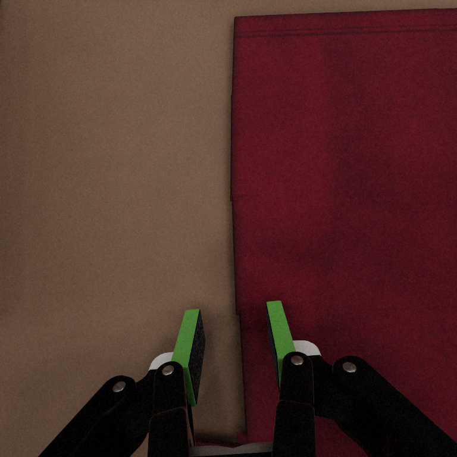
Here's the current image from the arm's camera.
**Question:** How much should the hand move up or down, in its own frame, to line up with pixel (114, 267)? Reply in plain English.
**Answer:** For the arm to point straight at pixel (114, 267), its up/down shift in the end effector's frame is 1.9 cm up.

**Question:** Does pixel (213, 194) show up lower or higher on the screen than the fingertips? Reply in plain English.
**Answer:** Pixel (213, 194) is higher in the picture.

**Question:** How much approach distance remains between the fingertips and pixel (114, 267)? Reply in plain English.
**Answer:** Moving straight along its axis, the tool tip reaches the level of pixel (114, 267) after 3.0 cm.

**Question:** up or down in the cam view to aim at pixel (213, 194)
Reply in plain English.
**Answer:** Judging by the wrist camera, the tool tip reaches alignment with pixel (213, 194) by moving up.

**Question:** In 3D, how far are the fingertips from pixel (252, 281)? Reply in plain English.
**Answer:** The gap between the jaw tips and pixel (252, 281) is about 2.7 cm.

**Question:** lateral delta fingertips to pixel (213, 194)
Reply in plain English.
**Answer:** Taken left-right from the claw, pixel (213, 194) is located 1.5 cm to the left.

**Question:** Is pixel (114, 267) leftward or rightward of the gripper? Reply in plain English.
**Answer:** To center on pixel (114, 267), the arm must translate left.

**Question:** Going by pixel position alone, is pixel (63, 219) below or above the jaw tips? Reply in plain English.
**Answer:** In the 2D image, pixel (63, 219) is above the jaw tips.

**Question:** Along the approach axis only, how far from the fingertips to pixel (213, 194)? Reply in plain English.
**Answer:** The remaining forward travel before the fingers are even with pixel (213, 194) is 5.0 cm.

